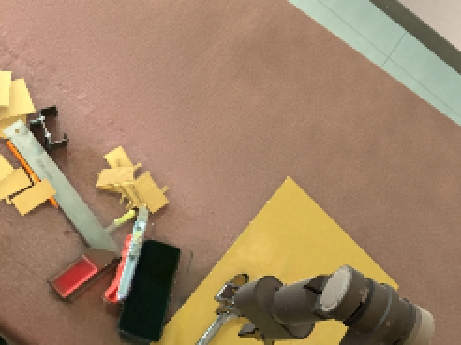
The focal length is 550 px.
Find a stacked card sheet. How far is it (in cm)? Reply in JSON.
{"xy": [15, 98], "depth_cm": 99.4}
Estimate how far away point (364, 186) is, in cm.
113.4
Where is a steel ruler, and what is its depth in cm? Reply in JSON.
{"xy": [38, 160], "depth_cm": 96.0}
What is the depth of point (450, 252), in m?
1.130
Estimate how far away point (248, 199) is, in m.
1.049
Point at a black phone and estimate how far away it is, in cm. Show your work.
Location: (158, 269)
Edge pixels: (137, 337), (165, 244)
Apparent size = √((165 - 137)² + (337 - 244)²) = 97 px
Physical size ≈ 16.0 cm
Depth = focal length × physical size / apparent size = 550 × 16.0 / 97 = 90.7 cm
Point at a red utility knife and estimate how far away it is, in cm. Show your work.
Location: (122, 276)
Edge pixels: (112, 302), (147, 212)
Apparent size = √((147 - 112)² + (302 - 212)²) = 97 px
Physical size ≈ 16.6 cm
Depth = focal length × physical size / apparent size = 550 × 16.6 / 97 = 94.1 cm
